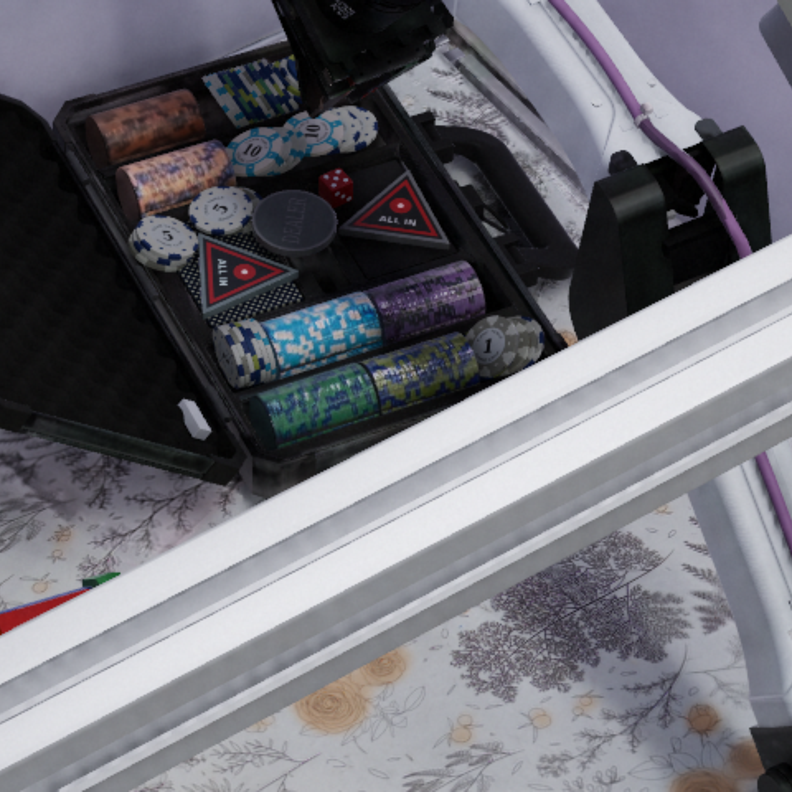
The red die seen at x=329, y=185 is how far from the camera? 2.56 m
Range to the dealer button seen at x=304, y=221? 2.54 m
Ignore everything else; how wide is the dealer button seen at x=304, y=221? 0.05 m
